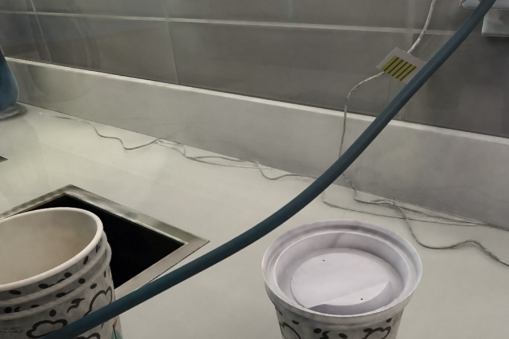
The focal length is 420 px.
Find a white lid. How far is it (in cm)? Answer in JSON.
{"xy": [308, 259], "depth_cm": 28.1}
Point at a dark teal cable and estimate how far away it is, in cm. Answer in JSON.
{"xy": [56, 338], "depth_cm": 23.5}
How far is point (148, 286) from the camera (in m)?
0.25
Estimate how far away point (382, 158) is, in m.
0.54
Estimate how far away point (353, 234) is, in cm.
28.5
